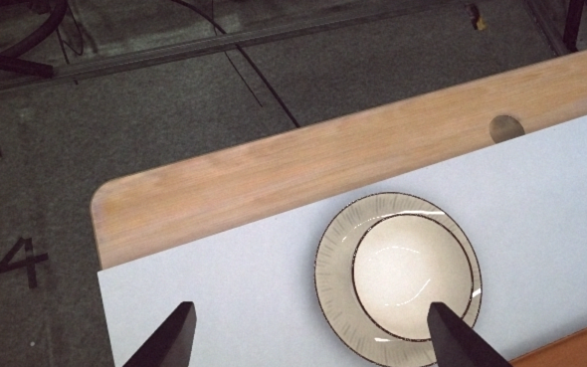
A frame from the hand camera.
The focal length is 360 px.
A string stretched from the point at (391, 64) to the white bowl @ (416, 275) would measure 1037 millimetres.
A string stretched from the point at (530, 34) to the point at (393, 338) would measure 1459 millimetres.
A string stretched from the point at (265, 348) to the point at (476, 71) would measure 1277 millimetres.
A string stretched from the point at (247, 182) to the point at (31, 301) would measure 863 millimetres.
